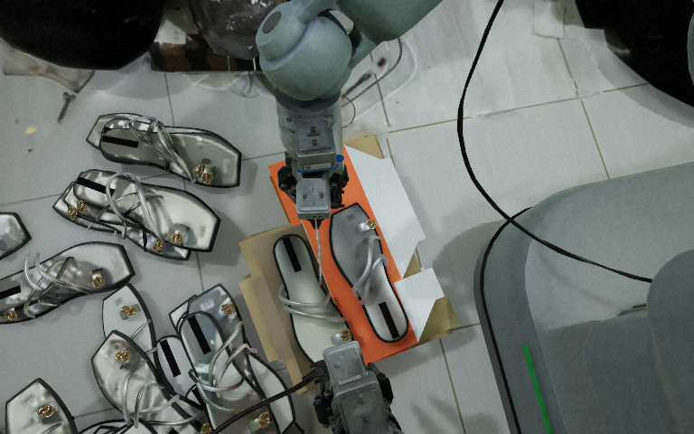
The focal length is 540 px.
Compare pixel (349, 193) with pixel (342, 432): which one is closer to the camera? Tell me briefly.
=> Pixel (342, 432), I think.
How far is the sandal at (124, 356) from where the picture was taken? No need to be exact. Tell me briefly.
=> The depth is 85 centimeters.
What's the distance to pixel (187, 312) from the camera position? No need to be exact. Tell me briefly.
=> It's 91 centimeters away.
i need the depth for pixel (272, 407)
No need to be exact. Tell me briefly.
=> It's 88 centimeters away.
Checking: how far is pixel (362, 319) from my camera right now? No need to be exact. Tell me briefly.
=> Somewhere near 90 centimeters.
